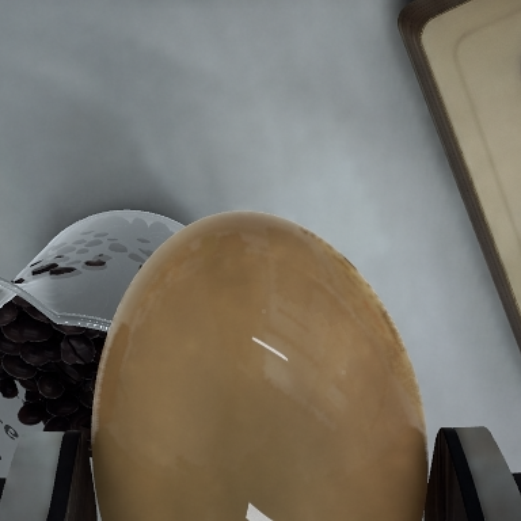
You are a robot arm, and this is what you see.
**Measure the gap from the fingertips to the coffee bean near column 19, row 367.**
The separation between the fingertips and the coffee bean near column 19, row 367 measures 0.125 metres.

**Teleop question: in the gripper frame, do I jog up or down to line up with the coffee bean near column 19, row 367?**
In the gripper frame, pointing straight at the coffee bean near column 19, row 367 requires the gripper to move down.

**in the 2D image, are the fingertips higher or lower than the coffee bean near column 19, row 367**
The fingertips are lower in the 2D image.

